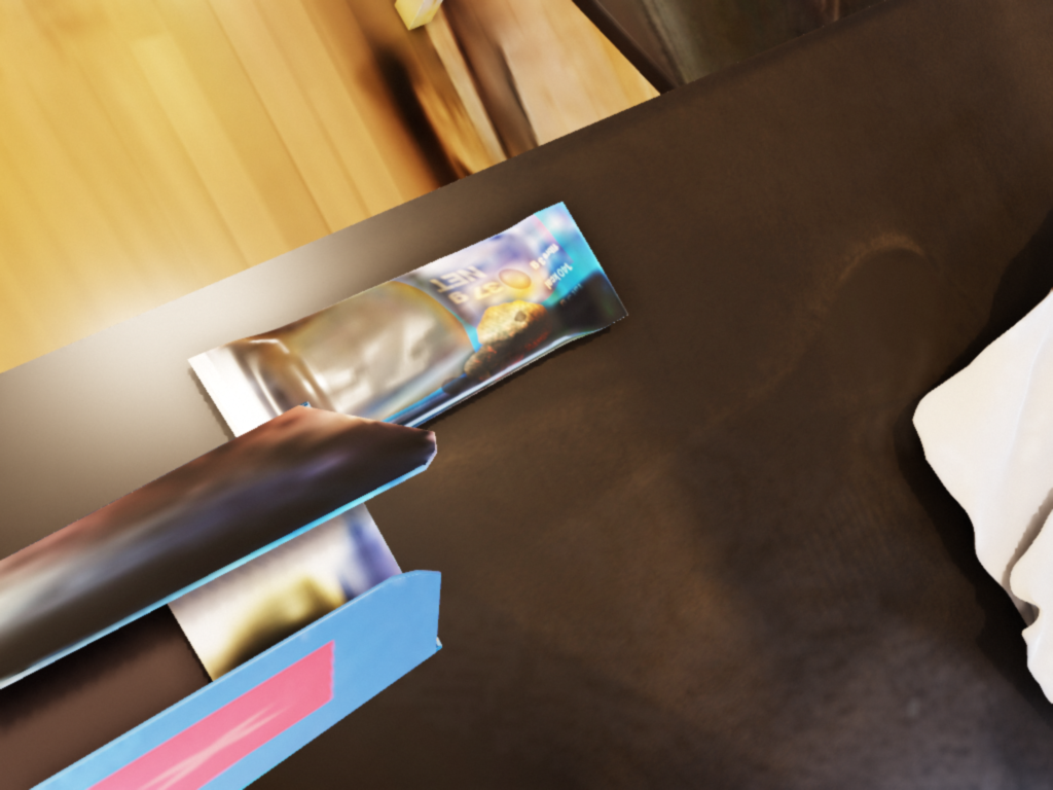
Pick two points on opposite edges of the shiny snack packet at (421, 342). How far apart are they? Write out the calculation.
Actual size ≈ 13.3 cm
Edge pixels: (228, 424), (601, 266)
Size in the image = √((601 − 228)² + (424 − 266)²) = 405 px
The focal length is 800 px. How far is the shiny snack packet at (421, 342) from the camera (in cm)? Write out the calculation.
Depth = focal length × actual size ÷ size in the image = 800 × 13.3 ÷ 405 = 26.3 cm
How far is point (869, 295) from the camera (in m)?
0.351
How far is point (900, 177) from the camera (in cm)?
36.7
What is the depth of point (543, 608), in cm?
27.2
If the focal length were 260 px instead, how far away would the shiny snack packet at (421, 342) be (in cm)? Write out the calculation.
Depth = focal length × actual size ÷ size in the image = 260 × 13.3 ÷ 405 = 8.5 cm
